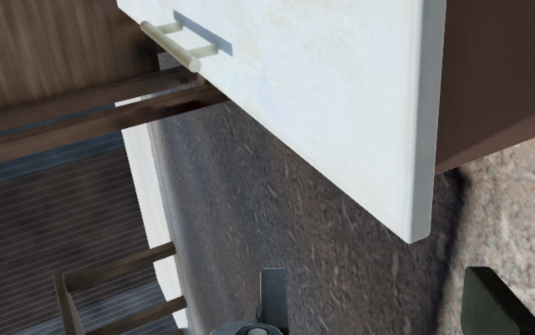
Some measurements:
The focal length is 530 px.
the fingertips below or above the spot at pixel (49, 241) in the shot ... Below.
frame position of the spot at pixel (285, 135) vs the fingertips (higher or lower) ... Higher.
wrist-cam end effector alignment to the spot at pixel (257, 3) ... Left by 1.5 inches and up by 3.9 inches.
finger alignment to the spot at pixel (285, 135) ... Left by 0.8 inches and up by 0.6 inches.
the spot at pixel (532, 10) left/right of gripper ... Right.
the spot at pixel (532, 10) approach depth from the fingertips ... 6.2 inches.
